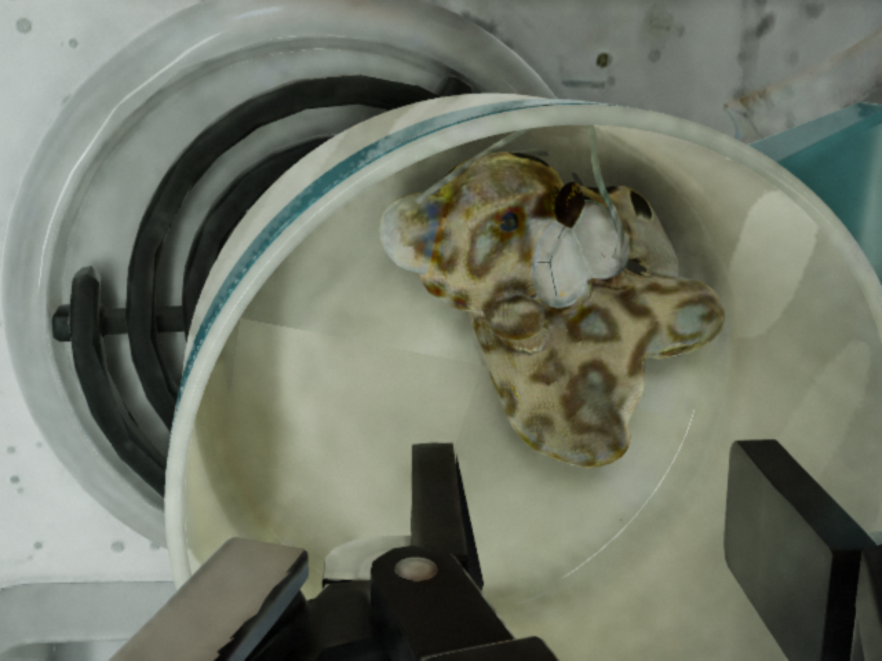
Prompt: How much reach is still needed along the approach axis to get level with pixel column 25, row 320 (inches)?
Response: 2.0

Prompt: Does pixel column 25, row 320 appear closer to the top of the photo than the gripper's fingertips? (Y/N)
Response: Y

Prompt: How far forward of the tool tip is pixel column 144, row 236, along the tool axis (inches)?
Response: 1.9

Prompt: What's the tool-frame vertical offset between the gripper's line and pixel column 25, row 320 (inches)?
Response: up: 0.4

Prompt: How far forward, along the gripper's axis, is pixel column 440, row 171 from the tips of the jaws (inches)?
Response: 2.1

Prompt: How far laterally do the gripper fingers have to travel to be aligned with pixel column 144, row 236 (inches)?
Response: left: 3.2

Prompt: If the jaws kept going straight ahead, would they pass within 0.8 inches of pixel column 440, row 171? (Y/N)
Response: N

